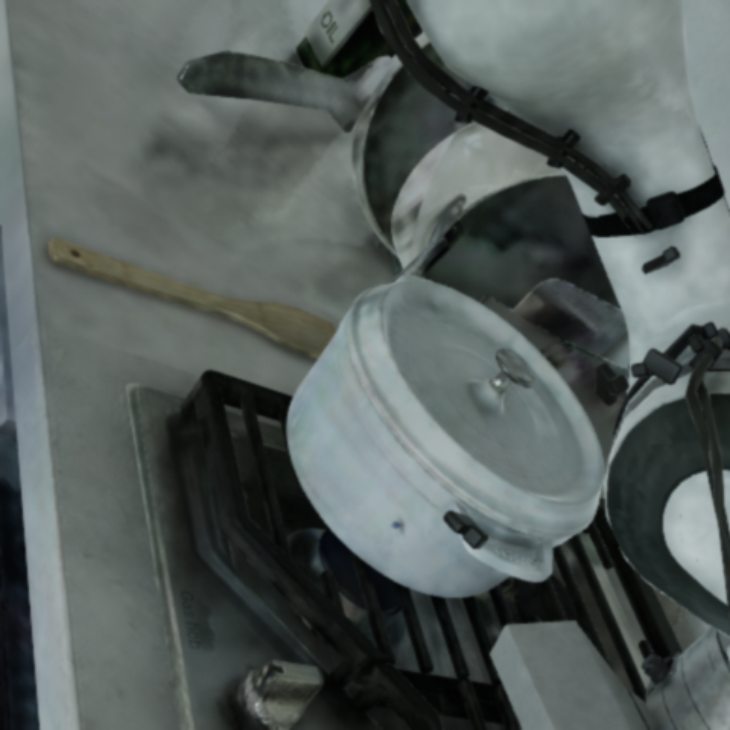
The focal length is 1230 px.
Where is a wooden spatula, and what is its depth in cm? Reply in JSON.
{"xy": [306, 326], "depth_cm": 114.4}
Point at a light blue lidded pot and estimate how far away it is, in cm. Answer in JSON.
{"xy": [342, 428], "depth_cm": 85.6}
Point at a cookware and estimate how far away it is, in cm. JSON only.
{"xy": [470, 402], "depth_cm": 90.9}
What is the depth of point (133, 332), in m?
0.975
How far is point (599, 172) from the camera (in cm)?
53.3
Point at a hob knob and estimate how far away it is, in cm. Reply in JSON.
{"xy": [262, 697], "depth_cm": 75.3}
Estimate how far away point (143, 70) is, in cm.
129.2
